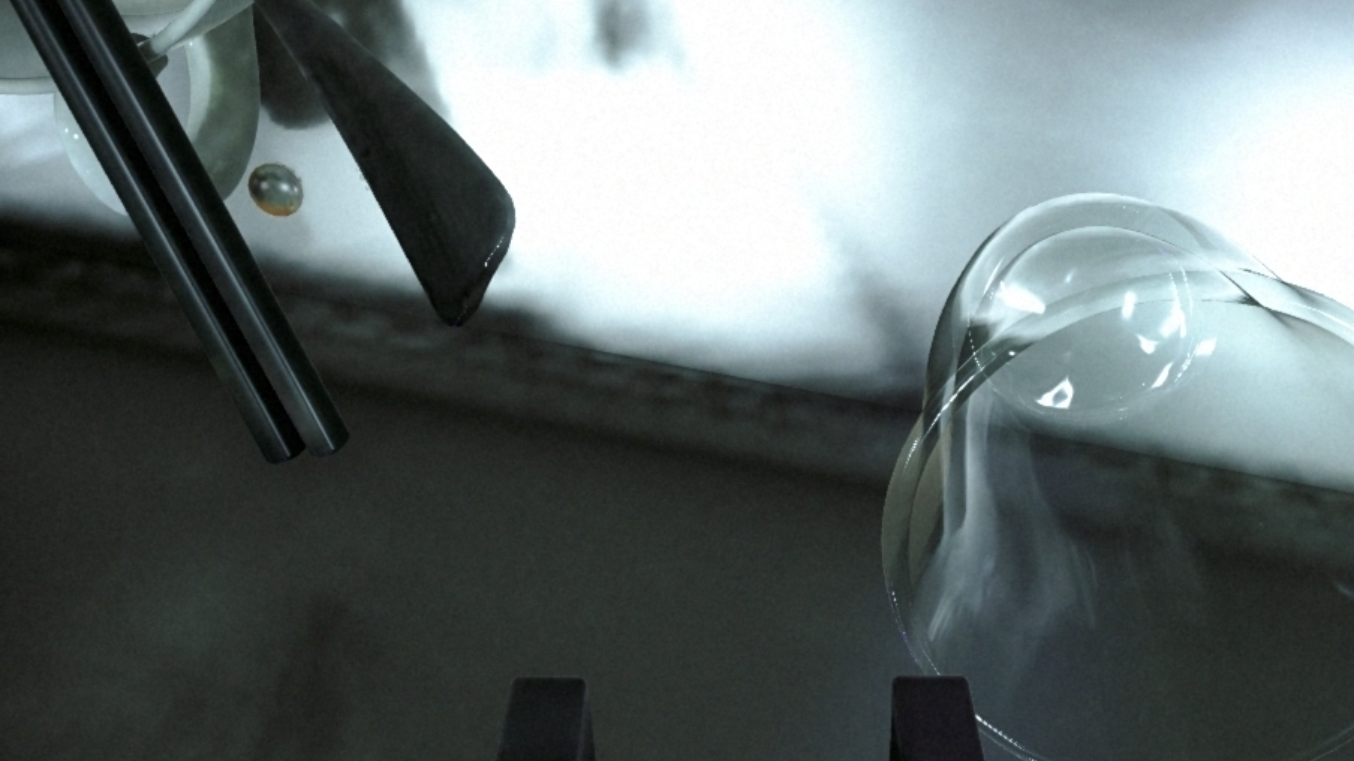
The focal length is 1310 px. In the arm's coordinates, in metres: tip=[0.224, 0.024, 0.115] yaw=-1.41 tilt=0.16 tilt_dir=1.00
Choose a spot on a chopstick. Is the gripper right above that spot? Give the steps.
Chopstick: pixel (95, 9)
Where the gripper would land: (850, 196)
Error right in the picture ≈ -0.121 m
Error up in the picture ≈ 0.053 m
Picture right, in the arm's axes = (cos(yaw), sin(yaw)) = (cos(-1.41), sin(-1.41)) = (0.160, -0.987)
Picture up, in the arm's axes = (-sin(yaw), cos(yaw)) = (0.987, 0.160)
Move = error right × picture right + error up × picture up = -0.121 × (0.160, -0.987) + 0.053 × (0.987, 0.160) = (0.033, 0.128) m
Target = tip + move = (0.224, 0.024) + (0.033, 0.128) = (0.257, 0.152) m
Length of the move = √(0.033² + 0.128²) = 0.132 m
Lined up (within 0.02 m)? 0.132 ≥ 0.02, so no
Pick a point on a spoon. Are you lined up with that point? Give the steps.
Spoon: pixel (460, 202)
Where the gripper would land: (850, 196)
Error right in the picture ≈ -0.046 m
Error up in the picture ≈ 0.036 m
Picture right, in the arm's axes = (cos(yaw), sin(yaw)) = (cos(-1.41), sin(-1.41)) = (0.160, -0.987)
Picture up, in the arm's axes = (-sin(yaw), cos(yaw)) = (0.987, 0.160)
Move = error right × picture right + error up × picture up = -0.046 × (0.160, -0.987) + 0.036 × (0.987, 0.160) = (0.028, 0.051) m
Target = tip + move = (0.224, 0.024) + (0.028, 0.051) = (0.252, 0.075) m
Length of the move = √(0.028² + 0.051²) = 0.058 m
Lined up (within 0.02 m)? 0.058 ≥ 0.02, so no
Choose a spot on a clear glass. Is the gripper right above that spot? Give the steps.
Clear glass: pixel (1269, 468)
Where the gripper would land: (850, 196)
Error right in the picture ≈ 0.086 m
Error up in the picture ≈ -0.034 m
Picture right, in the arm's axes = (cos(yaw), sin(yaw)) = (cos(-1.41), sin(-1.41)) = (0.160, -0.987)
Picture up, in the arm's axes = (-sin(yaw), cos(yaw)) = (0.987, 0.160)
Move = error right × picture right + error up × picture up = 0.086 × (0.160, -0.987) + (-0.034) × (0.987, 0.160) = (-0.020, -0.090) m
Target = tip + move = (0.224, 0.024) + (-0.020, -0.090) = (0.204, -0.066) m
Length of the move = √((-0.020)² + (-0.090)²) = 0.092 m
Lined up (within 0.02 m)? 0.092 ≥ 0.02, so no
